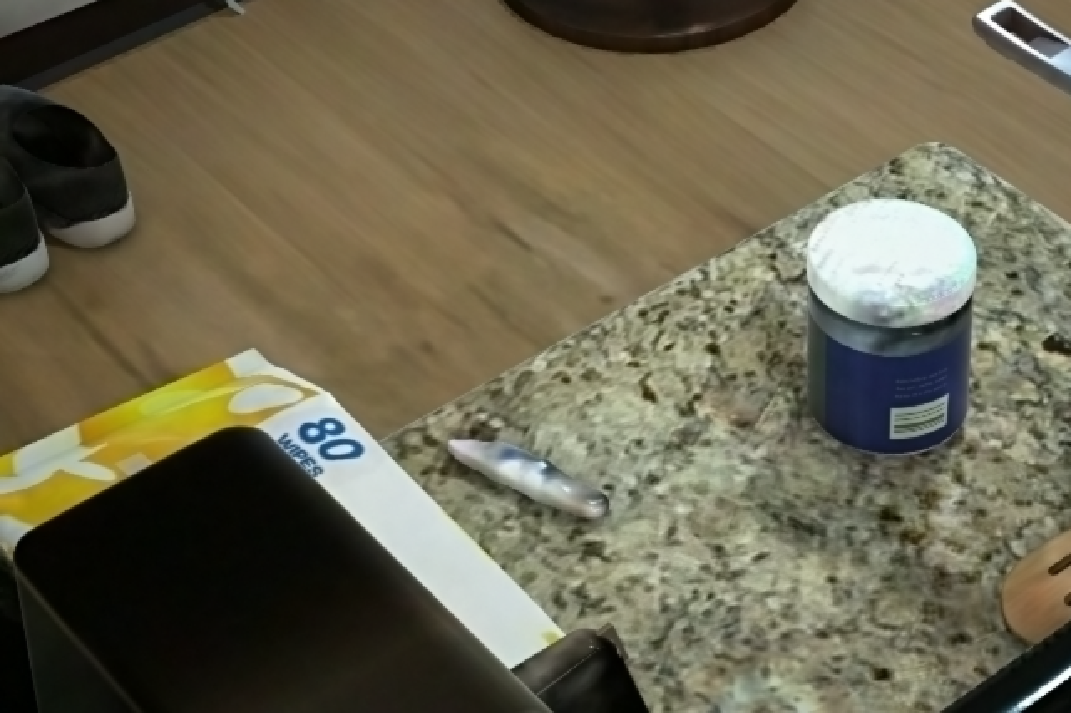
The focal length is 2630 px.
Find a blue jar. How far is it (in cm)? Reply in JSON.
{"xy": [854, 390], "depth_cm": 104.2}
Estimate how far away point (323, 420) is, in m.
1.005
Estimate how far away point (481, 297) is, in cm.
247.2
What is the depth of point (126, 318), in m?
2.455
